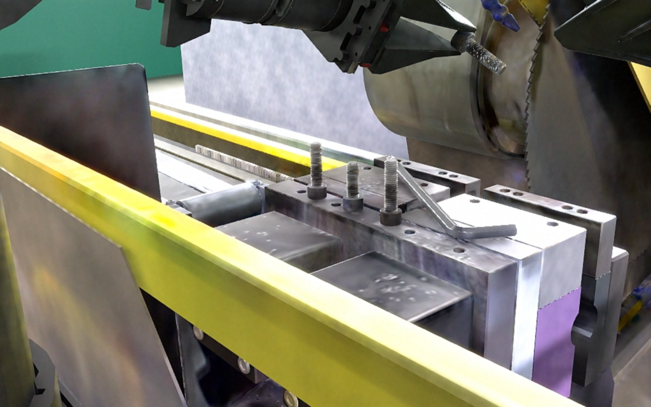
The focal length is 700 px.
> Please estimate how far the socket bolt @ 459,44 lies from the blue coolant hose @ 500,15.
Approx. 0.174 m
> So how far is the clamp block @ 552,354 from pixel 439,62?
Approx. 0.407 m
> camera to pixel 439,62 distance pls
Approx. 0.803 m
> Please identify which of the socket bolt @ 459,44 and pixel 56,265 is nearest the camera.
Pixel 56,265
